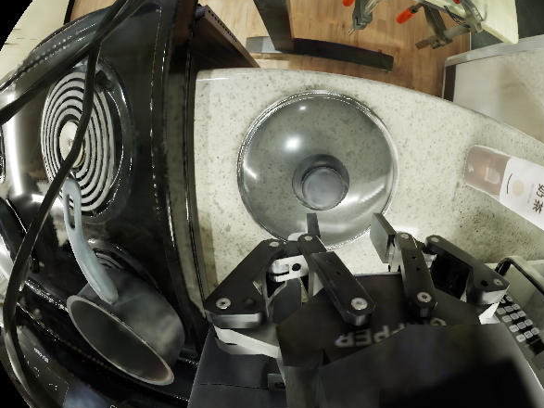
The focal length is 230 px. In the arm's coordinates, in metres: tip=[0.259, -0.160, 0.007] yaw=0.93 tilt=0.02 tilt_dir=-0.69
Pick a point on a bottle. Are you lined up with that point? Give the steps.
Bottle: at (507, 178)
Where the gripper would land: (333, 200)
Gap right in the image ≈ 0.196 m
Gap up in the image ≈ 0.037 m
Image right, in the arm's axes = (cos(yaw), sin(yaw)) = (cos(0.93), sin(0.93)) = (0.598, 0.802)
Image up, in the arm's axes = (-sin(yaw), cos(yaw)) = (-0.802, 0.598)
Move = gap right · image right + gap up · image up = 0.196 · (0.598, 0.802) + 0.037 · (-0.802, 0.598) = (0.088, 0.179) m
New position = tip + move = (0.259, -0.160) + (0.088, 0.179) = (0.347, 0.019) m
Distance to move = √(0.088² + 0.179²) = 0.199 m
Lined up (within 0.02 m)? 0.199 ≥ 0.02, so no
